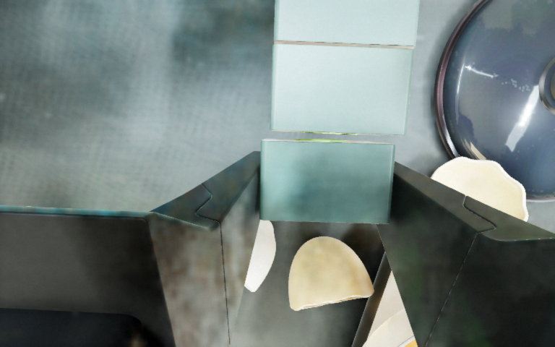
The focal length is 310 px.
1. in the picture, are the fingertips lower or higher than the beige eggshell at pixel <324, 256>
higher
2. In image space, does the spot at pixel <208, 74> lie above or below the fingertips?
above
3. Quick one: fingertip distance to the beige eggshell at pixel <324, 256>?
about 0.059 meters
